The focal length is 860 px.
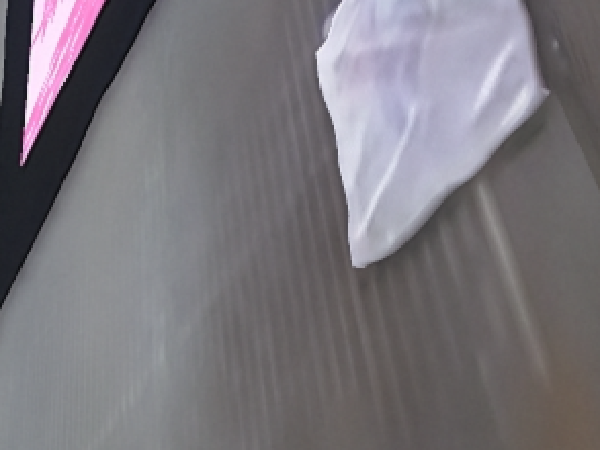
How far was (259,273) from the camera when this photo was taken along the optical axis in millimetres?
371

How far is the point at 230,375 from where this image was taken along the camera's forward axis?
37.6 cm

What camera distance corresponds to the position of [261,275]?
369 mm

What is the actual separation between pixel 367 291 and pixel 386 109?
0.062m

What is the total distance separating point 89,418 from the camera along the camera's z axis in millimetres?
527

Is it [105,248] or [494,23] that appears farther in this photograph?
[105,248]

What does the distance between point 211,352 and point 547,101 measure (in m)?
0.216

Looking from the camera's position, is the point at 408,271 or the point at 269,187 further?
the point at 269,187

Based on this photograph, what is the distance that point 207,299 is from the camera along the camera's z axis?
41.2 centimetres

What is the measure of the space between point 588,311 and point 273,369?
0.164 meters

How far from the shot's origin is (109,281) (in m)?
0.547

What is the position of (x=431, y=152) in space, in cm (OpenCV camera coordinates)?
(4.1, -2.3, 27.1)

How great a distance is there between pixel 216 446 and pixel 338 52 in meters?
0.168

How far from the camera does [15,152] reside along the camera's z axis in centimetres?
87.3

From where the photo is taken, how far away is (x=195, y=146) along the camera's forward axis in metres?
0.466

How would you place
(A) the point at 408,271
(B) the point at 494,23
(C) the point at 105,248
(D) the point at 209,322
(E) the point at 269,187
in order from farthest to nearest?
1. (C) the point at 105,248
2. (D) the point at 209,322
3. (E) the point at 269,187
4. (A) the point at 408,271
5. (B) the point at 494,23

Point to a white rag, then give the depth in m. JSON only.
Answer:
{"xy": [418, 31], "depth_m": 0.289}

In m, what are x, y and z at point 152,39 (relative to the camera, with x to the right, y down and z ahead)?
(-0.091, -0.119, 0.573)
